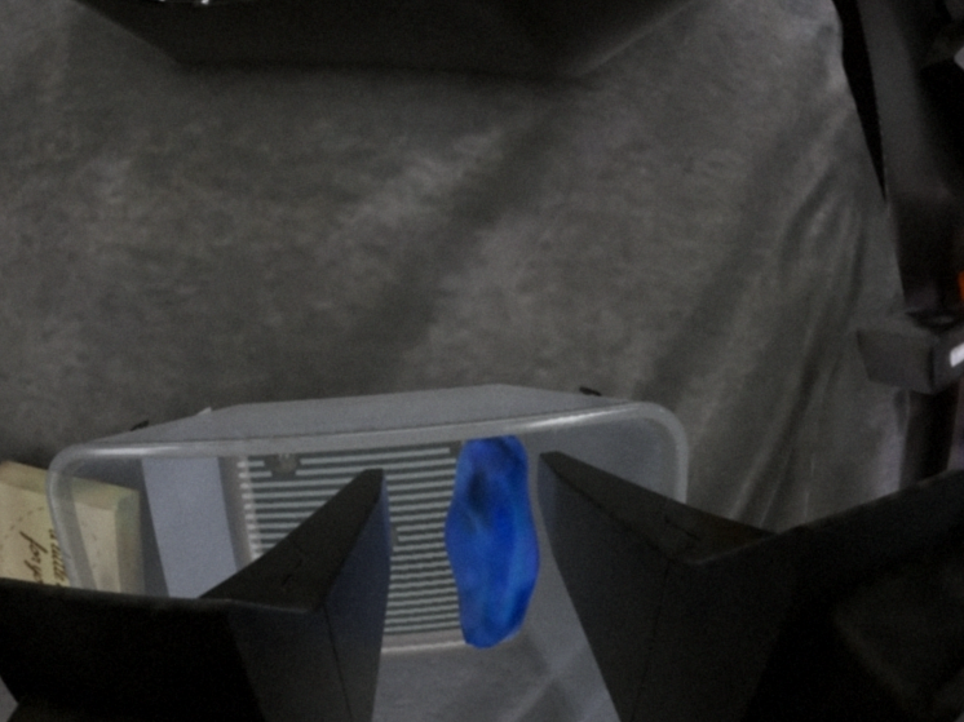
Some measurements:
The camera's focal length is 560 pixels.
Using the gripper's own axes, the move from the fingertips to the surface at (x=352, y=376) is 1.0 in left, 0.3 in up and 1.8 in forward.
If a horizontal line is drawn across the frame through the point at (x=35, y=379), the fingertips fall below it.
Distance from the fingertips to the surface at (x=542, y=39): 4.0 in.
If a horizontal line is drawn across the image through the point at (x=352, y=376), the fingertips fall below it.
